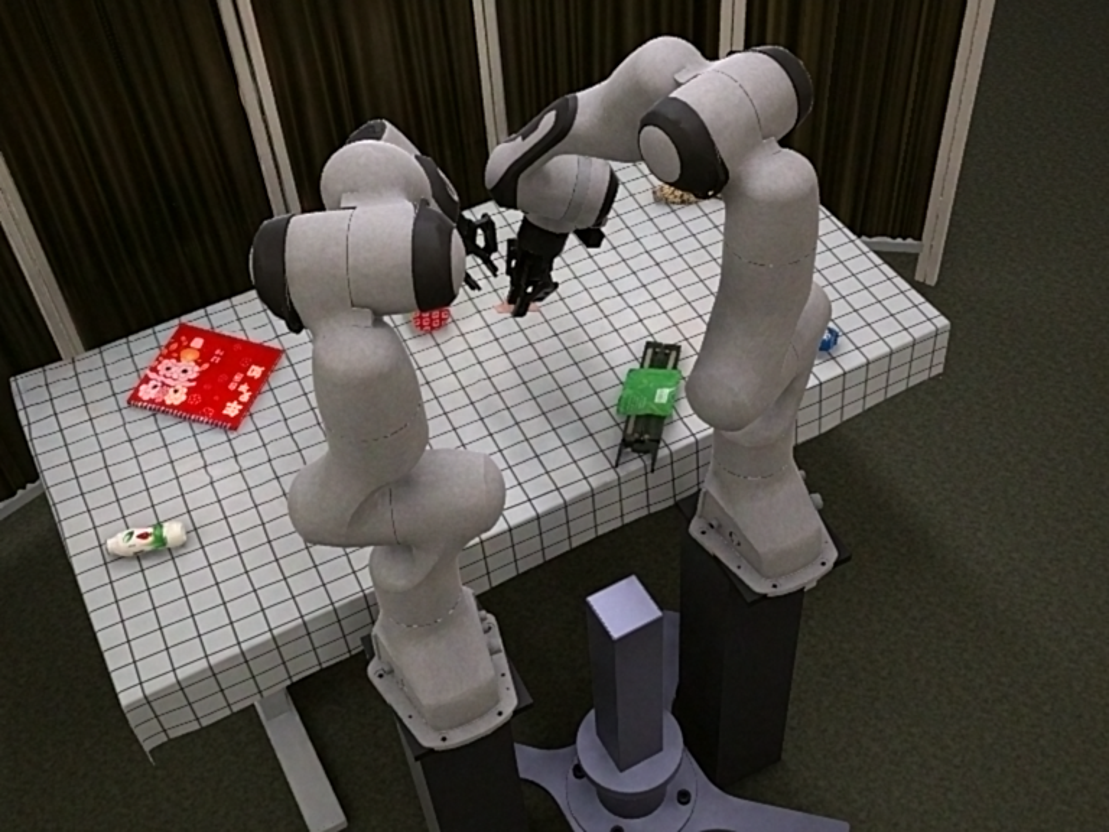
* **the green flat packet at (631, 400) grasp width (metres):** 0.08
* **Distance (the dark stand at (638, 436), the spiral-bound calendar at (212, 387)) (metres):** 0.71
